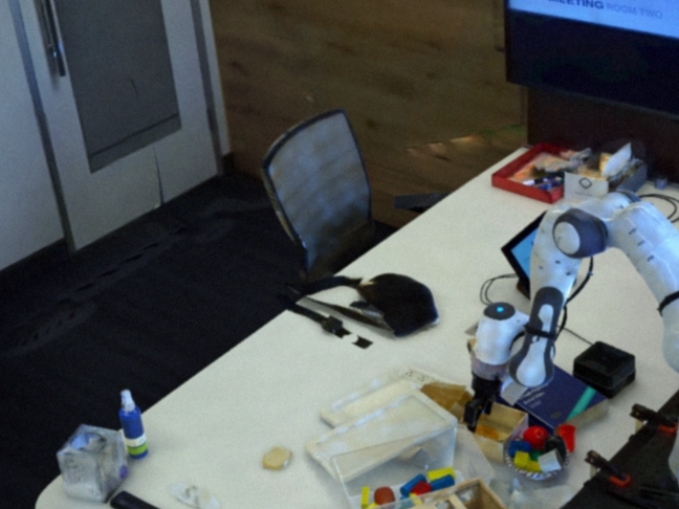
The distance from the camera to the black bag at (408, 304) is 11.1 feet.
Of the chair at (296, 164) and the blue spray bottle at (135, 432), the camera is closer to the blue spray bottle.
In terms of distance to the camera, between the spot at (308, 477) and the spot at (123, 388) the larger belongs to the spot at (123, 388).
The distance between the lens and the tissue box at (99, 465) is 9.1 feet.
